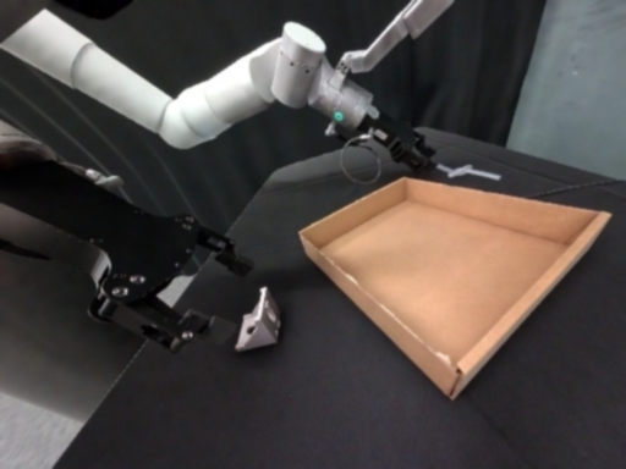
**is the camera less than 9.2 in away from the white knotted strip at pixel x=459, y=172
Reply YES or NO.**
NO

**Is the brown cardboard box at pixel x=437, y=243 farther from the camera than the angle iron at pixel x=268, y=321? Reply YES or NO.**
YES

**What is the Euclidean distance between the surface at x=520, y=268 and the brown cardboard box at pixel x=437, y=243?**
3 in or so.

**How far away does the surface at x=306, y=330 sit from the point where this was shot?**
Around 7 in.

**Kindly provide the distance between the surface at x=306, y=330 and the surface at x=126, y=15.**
Best guess: 51 in.

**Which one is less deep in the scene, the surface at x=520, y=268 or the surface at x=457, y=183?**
The surface at x=520, y=268, it seems.

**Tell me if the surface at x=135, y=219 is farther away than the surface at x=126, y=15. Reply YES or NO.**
NO

